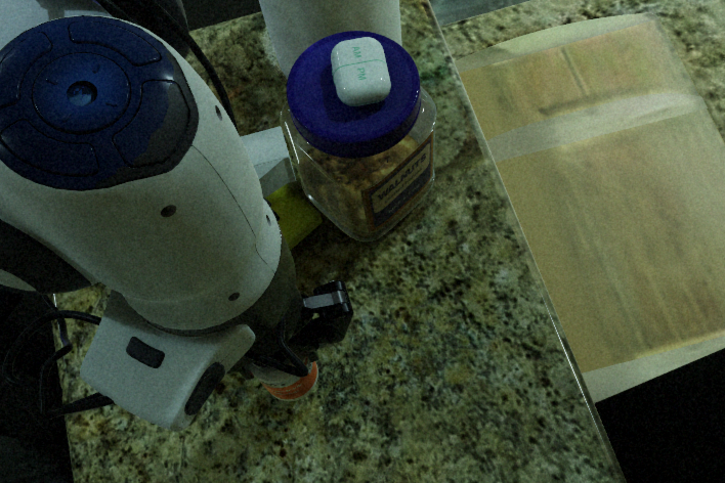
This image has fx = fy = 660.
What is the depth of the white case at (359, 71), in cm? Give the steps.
Real span: about 4.5 cm
Edge pixels: (332, 77), (386, 66)
Span in pixels = sqrt((386 - 332)^2 + (77 - 66)^2) = 55 px
Distance from the camera = focal length * real span / span in pixels = 660 * 4.5 / 55 = 54.0 cm
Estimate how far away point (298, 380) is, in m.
0.547
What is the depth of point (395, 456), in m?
0.620
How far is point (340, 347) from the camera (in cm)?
65.7
